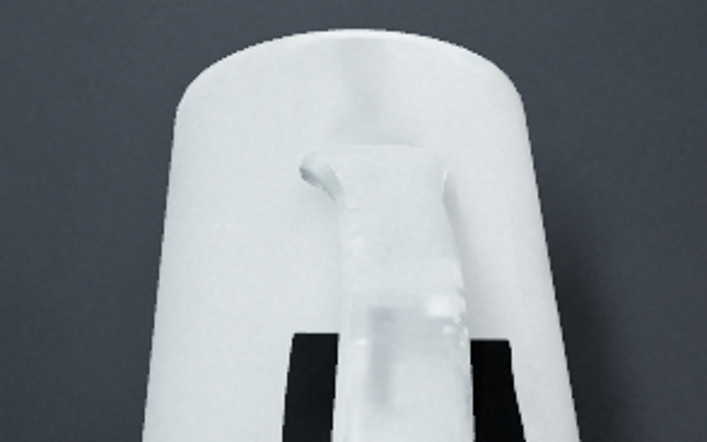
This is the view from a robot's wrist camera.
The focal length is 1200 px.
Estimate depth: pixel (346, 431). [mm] 140 millimetres
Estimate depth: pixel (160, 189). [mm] 304 millimetres
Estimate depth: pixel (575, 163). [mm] 300 millimetres
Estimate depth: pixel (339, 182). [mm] 184 millimetres
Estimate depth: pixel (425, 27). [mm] 310 millimetres
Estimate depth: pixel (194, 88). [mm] 225 millimetres
